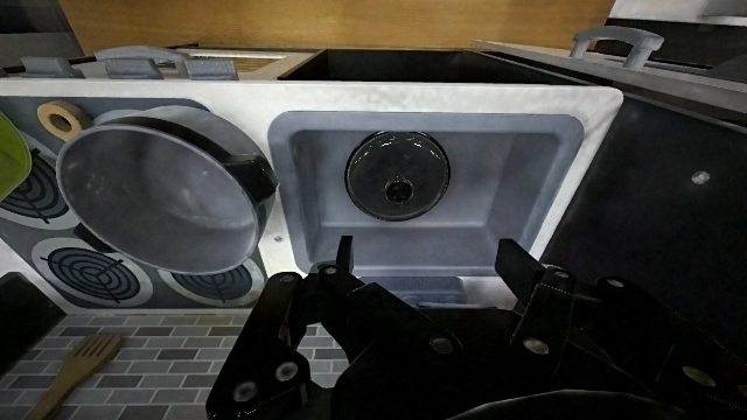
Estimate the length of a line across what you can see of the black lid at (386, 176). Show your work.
Real size ~ 12.1 cm
Endpoints: (344, 175), (450, 178)
Apparent size = sqrt((450 - 344)**2 + (178 - 175)**2) = 106 px
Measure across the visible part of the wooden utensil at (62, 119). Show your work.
Real size ~ 2.8 cm
Endpoints: (50, 131), (76, 106)
Apparent size = sqrt((76 - 50)**2 + (131 - 106)**2) = 36 px
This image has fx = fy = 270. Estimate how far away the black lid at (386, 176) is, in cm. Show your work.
Distance = focal length * real size / apparent size = 270 * 12.1 / 106 = 30.8 cm
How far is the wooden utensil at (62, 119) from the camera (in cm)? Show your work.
Distance = focal length * real size / apparent size = 270 * 2.8 / 36 = 21.0 cm
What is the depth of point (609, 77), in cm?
22.8
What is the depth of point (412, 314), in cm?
8.3
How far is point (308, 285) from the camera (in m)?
0.113
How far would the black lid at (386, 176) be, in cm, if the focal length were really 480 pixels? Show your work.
Distance = focal length * real size / apparent size = 480 * 12.1 / 106 = 54.8 cm
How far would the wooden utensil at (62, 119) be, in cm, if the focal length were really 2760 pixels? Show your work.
Distance = focal length * real size / apparent size = 2760 * 2.8 / 36 = 214.7 cm
